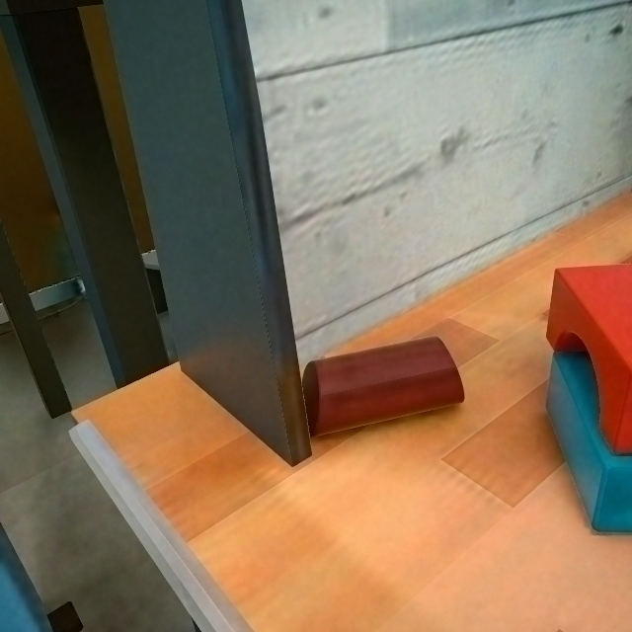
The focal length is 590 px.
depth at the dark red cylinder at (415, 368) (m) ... 0.210
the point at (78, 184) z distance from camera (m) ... 0.403
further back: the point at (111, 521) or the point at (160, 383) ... point at (111, 521)
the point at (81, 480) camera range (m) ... 0.970
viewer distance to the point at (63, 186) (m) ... 0.402
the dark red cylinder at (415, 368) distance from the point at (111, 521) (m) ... 0.815
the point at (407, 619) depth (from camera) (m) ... 0.156
